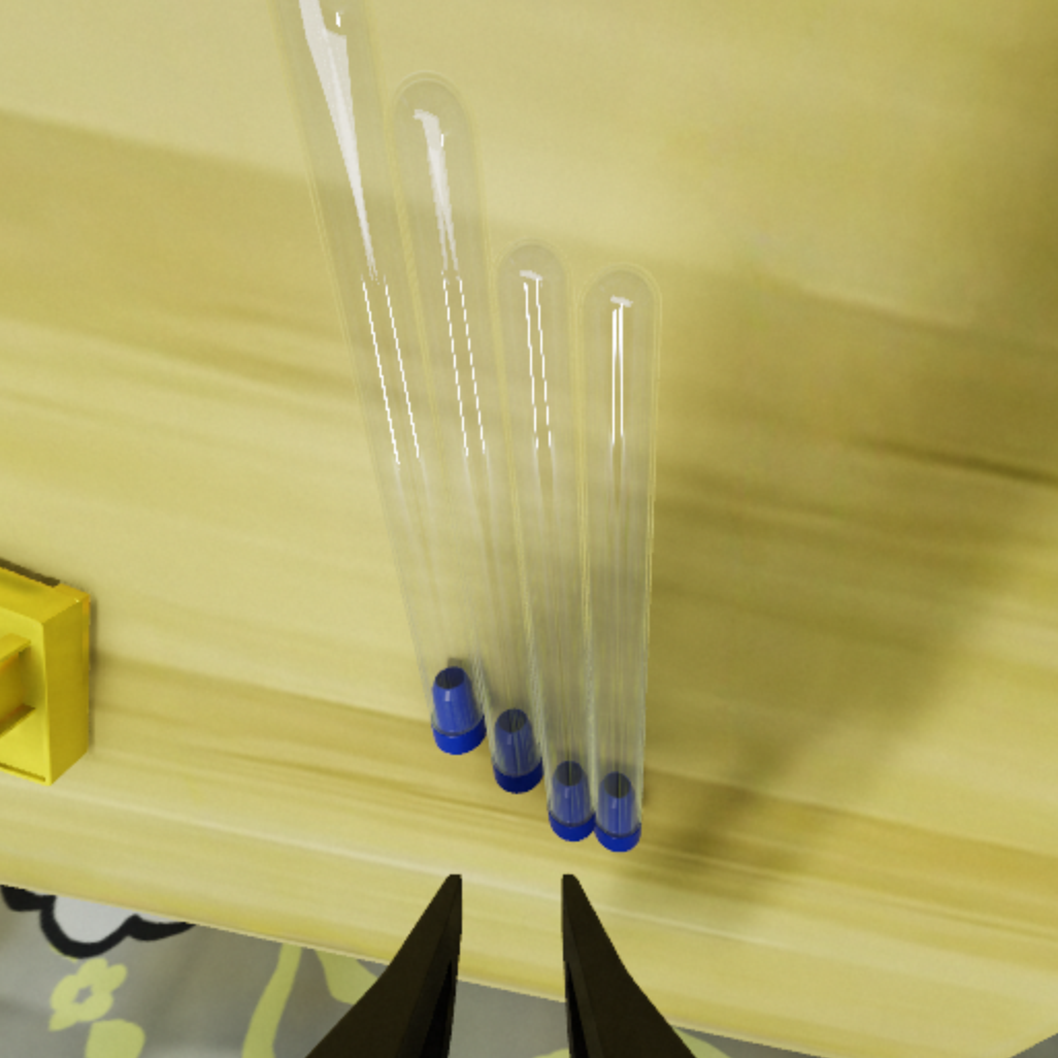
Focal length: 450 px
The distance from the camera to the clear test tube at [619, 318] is 7.6 cm.
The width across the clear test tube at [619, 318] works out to 1.5 cm.
